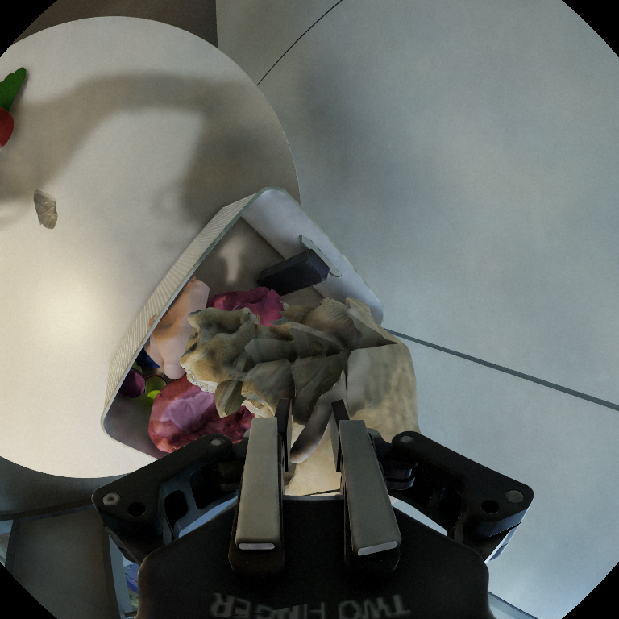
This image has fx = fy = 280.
<question>How far off is the surface at (512,195) from the black eraser block seen at (309,274)? Roughly is fine.</question>
<answer>around 38 centimetres</answer>
<question>How far off is the surface at (66,394) from the surface at (31,384)? Roughly is fine.</question>
<answer>around 7 centimetres</answer>
<question>How far off is the surface at (135,164) from the surface at (158,431)? Roughly is fine.</question>
<answer>around 40 centimetres</answer>
<question>How far off is the surface at (528,196) from the surface at (66,366)? Roughly is fine.</question>
<answer>around 82 centimetres</answer>
<question>camera to the surface at (66,394) distance pls
Roughly is fine.</question>
<answer>around 33 centimetres</answer>
<question>Depth to the surface at (512,195), please. Roughly is fine.</question>
<answer>around 35 centimetres</answer>
